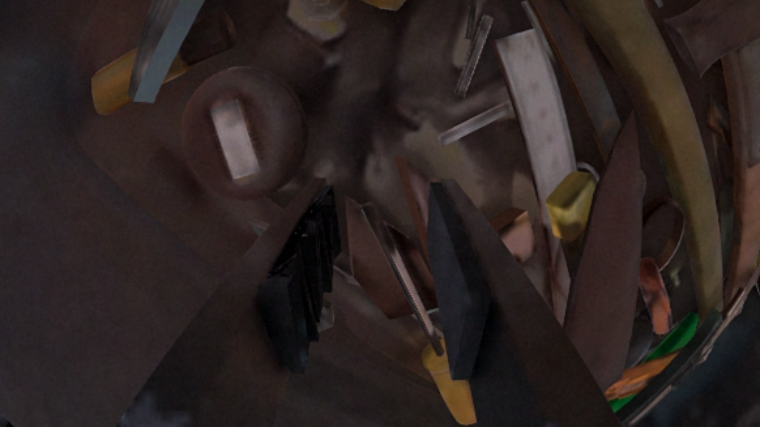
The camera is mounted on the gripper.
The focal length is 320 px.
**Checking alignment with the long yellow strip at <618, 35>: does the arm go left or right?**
right

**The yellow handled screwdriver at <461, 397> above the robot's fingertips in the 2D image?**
no

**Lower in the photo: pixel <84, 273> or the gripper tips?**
pixel <84, 273>

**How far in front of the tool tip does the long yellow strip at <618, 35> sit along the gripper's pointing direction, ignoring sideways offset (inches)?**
approx. 0.8 inches

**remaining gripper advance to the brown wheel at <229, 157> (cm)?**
approx. 1.5 centimetres

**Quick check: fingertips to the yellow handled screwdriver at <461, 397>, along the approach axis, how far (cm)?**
approx. 0.8 centimetres

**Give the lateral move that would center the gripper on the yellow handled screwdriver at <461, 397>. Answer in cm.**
3.8 centimetres to the right

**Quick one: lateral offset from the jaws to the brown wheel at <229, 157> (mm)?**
51 millimetres to the left

